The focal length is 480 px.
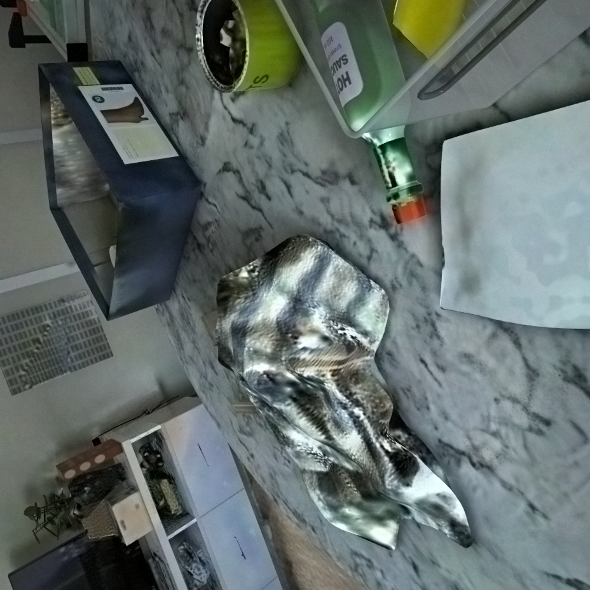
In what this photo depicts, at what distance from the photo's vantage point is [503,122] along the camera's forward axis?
309 mm

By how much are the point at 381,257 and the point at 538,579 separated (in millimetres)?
306

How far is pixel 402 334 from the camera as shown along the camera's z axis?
0.444m

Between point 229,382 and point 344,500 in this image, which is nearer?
point 344,500

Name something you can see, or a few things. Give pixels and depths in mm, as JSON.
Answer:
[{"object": "crumpled cloth", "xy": [333, 333], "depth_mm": 494}, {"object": "green bottle", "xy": [394, 158], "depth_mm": 345}, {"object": "dark blue open box", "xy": [121, 131], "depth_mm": 642}]

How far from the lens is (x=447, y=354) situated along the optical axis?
1.344ft

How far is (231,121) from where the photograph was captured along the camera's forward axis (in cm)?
54.9

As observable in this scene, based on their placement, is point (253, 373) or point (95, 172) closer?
point (253, 373)

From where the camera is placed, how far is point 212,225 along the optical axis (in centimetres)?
66.4

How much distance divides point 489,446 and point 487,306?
13.7 centimetres

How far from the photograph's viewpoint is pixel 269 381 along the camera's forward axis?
0.523 meters

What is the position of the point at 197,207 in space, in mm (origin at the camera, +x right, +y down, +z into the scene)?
(-140, -125, 683)

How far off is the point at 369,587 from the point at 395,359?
37.2cm

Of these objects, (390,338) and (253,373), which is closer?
(390,338)

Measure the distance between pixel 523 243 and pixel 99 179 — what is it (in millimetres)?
818

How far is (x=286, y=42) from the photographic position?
41.2cm

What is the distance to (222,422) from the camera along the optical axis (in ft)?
2.861

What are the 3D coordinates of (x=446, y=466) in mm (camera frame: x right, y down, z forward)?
(144, 162, 454)
